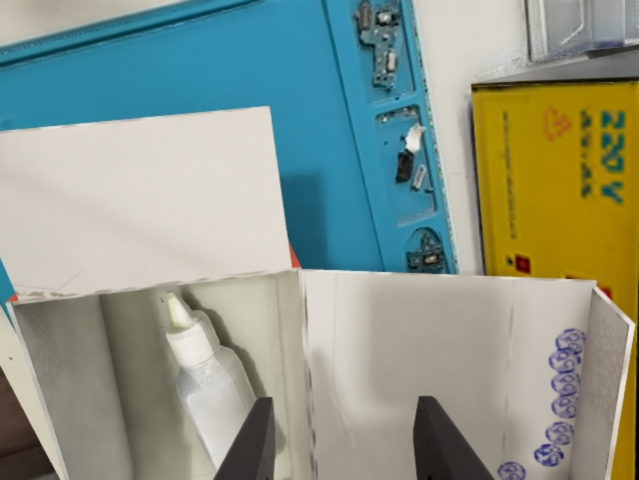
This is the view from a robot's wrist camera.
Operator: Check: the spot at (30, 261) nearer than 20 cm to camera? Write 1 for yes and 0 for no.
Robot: 1
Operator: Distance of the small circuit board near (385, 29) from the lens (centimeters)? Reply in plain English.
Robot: I'd estimate 24.2 cm.
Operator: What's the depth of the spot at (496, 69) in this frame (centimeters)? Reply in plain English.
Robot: Depth: 26.4 cm.
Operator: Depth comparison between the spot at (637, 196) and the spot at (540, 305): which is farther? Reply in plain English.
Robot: The farther one is the spot at (637, 196).
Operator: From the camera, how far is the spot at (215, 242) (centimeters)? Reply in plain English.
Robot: It's about 15.8 cm away.
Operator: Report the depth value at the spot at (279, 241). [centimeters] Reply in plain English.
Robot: About 16.5 cm from the camera.
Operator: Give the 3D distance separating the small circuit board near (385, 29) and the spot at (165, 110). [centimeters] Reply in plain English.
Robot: 11.2 cm or so.
